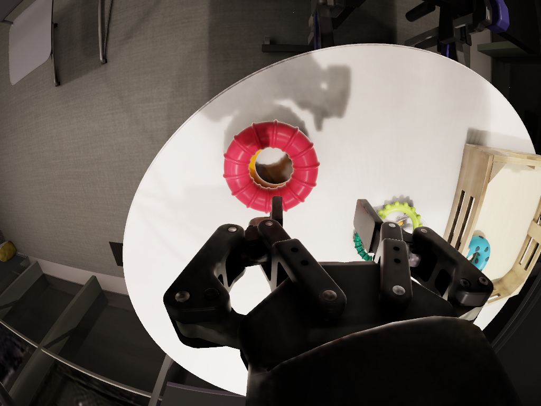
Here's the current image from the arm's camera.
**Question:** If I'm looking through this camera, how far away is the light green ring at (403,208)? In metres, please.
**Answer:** Roughly 0.278 metres.

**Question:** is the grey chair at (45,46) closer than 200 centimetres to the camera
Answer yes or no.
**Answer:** Yes

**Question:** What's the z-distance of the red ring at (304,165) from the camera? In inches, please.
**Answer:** 8.8 inches or so.

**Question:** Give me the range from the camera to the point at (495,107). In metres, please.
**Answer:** Maybe 0.226 metres.

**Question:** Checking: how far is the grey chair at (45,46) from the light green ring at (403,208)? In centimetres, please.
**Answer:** Around 154.6 centimetres.

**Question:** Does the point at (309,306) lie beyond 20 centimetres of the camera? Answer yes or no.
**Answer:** No

